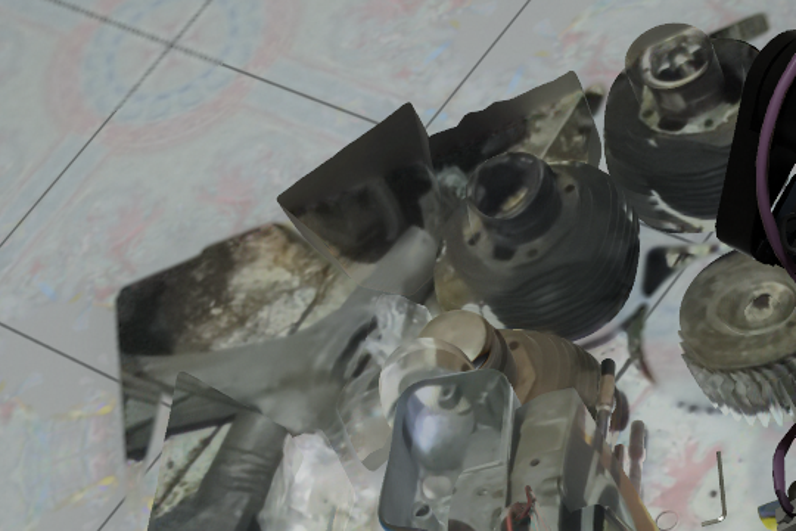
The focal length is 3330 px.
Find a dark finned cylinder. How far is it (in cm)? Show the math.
Pixel: (571, 244)
Endpoints: (444, 228), (638, 262)
Apparent span = √((638 − 444)² + (262 − 228)²) = 197 px
Physical span ≈ 14.9 cm
Depth = focal length × physical span / apparent span = 3330 × 14.9 / 197 = 251.9 cm
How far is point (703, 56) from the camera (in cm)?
245.5
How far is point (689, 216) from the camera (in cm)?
245.2
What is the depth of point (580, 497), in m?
2.028
